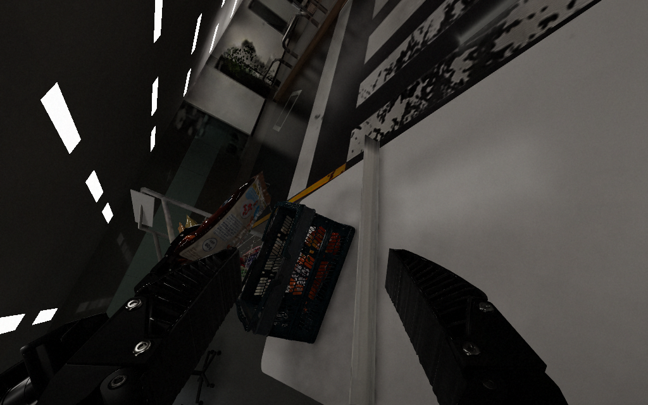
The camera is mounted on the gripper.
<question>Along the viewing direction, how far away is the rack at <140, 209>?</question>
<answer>141.7 cm</answer>
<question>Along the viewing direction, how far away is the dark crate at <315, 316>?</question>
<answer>65.9 cm</answer>
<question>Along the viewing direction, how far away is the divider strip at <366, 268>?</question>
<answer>54.0 cm</answer>
